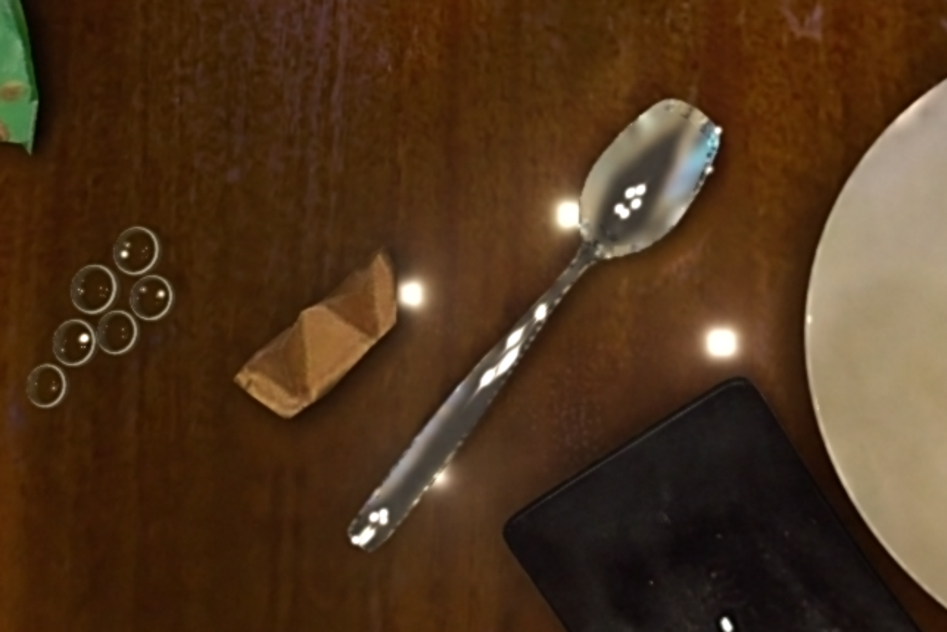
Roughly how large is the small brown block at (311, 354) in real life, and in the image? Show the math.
True size: about 7.2 cm
Edge pixels: (260, 400), (397, 278)
Size in pixels = sqrt((397 - 260)^2 + (400 - 278)^2) = 183 px
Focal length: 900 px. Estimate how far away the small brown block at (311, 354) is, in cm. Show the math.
Depth = focal length * true size / size in pixels = 900 * 7.2 / 183 = 35.4 cm
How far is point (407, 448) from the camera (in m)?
0.351
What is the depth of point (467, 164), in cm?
36.5
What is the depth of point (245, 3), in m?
0.391
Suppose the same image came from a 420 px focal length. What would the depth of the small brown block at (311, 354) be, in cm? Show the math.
Depth = focal length * true size / size in pixels = 420 * 7.2 / 183 = 16.5 cm
